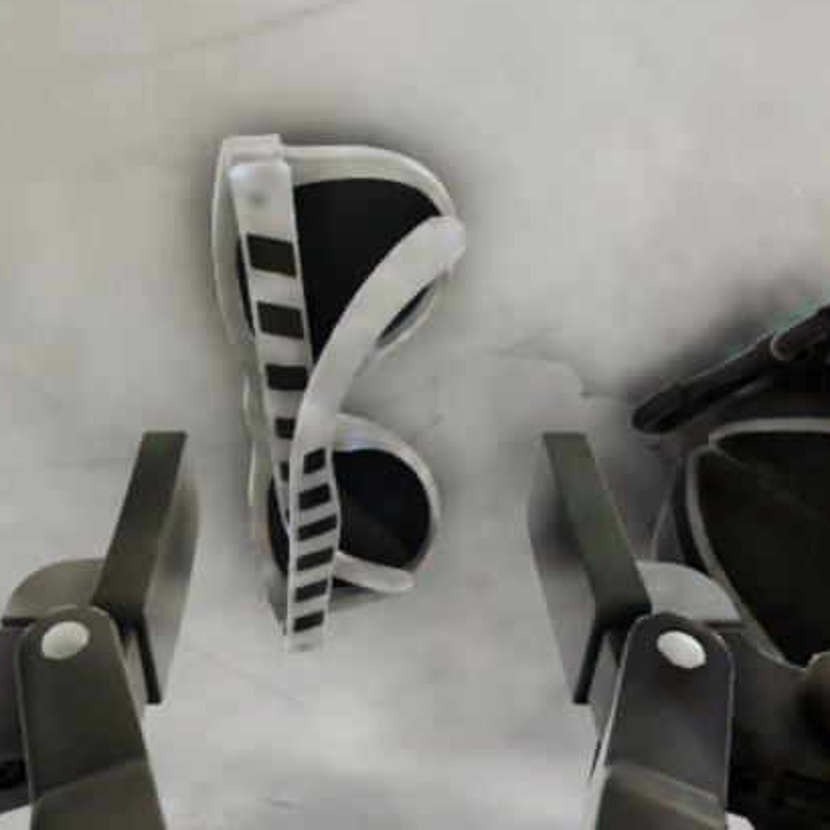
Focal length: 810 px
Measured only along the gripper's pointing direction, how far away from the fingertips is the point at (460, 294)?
~3.0 cm
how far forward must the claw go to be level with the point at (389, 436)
~2.7 cm
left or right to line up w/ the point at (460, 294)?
right
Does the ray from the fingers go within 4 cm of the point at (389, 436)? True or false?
true
